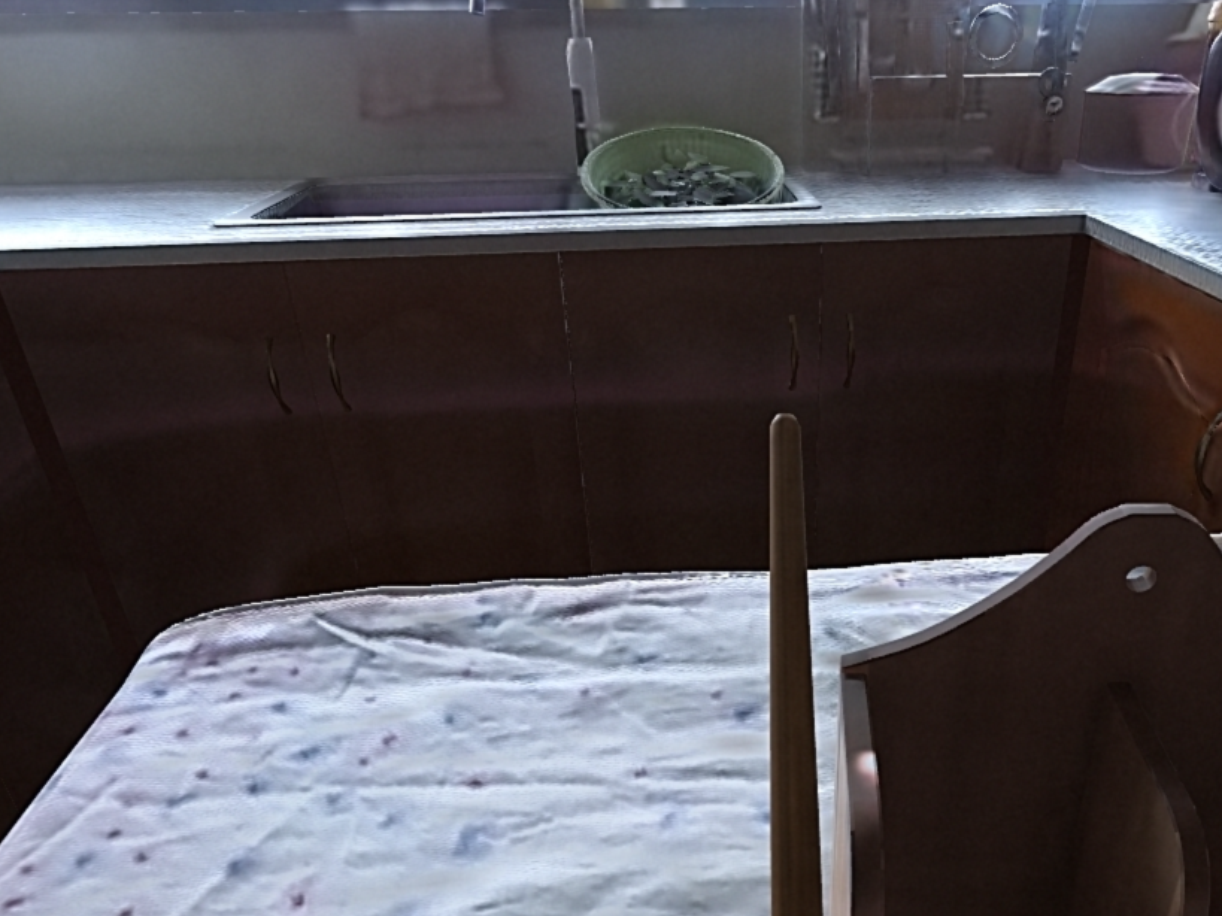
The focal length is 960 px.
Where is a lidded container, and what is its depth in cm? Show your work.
Pixel: (1131, 133)
Edge pixels: (1133, 174), (1143, 58)
Apparent size = √((1143 - 1133)² + (174 - 58)²) = 116 px
Physical size ≈ 18.5 cm
Distance = focal length · physical size / apparent size = 960 · 18.5 / 116 = 153.1 cm
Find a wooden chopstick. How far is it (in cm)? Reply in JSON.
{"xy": [800, 906], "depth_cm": 10.7}
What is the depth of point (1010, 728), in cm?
25.5
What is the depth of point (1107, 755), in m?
0.245
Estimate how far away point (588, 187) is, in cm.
141.9
